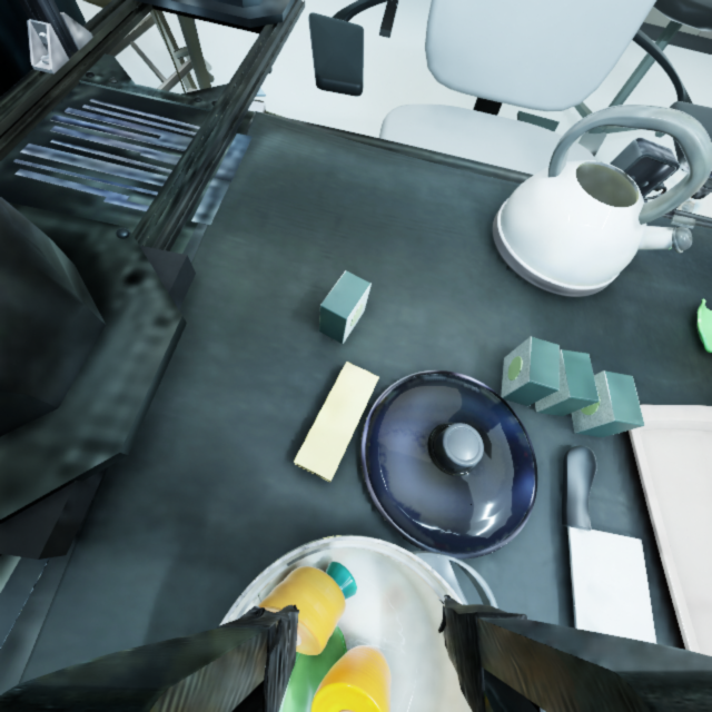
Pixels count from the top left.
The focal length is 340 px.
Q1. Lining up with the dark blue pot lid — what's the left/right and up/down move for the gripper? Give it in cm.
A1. right by 5.1 cm, up by 3.4 cm

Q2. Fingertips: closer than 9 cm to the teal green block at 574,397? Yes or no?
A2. no

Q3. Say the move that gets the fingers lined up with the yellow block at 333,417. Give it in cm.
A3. left by 1.9 cm, up by 5.8 cm

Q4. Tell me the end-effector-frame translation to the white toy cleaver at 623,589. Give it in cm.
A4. right by 15.7 cm, down by 4.3 cm, forward by 10.5 cm

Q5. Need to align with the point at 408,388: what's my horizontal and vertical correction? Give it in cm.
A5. right by 3.3 cm, up by 7.7 cm

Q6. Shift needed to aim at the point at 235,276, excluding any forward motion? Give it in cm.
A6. left by 10.2 cm, up by 16.9 cm

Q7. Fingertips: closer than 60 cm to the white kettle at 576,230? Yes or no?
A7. yes

